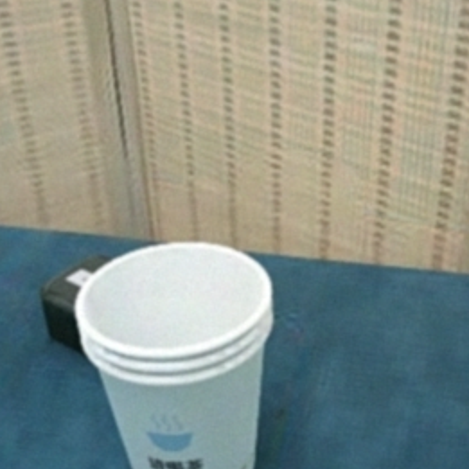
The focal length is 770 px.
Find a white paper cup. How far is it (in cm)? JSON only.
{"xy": [225, 300], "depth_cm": 32.3}
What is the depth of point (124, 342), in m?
0.32
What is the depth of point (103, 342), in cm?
26.0
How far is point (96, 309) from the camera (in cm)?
29.3
